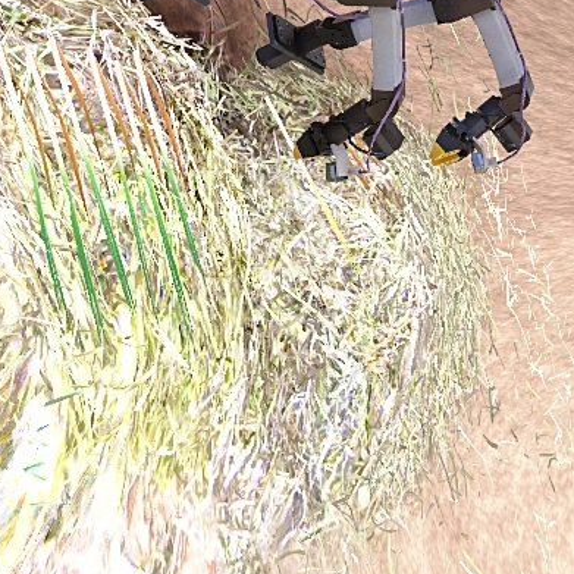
The Euclidean distance from the green stalk located at (41, 219) to the point at (276, 257) measures 0.81m.
Seen from the camera, the point at (276, 257) lies at a depth of 2.35m.
The distance from the point at (480, 300) to the point at (24, 140) is 1.98m.
Comparing how far the green stalk located at (41, 219) and the point at (451, 5) are from the camera, the farther is the point at (451, 5).
Seen from the camera, the point at (126, 146) lies at a depth of 1.85m.
Between the point at (470, 176) and the point at (24, 140), the more distant from the lens is the point at (470, 176).
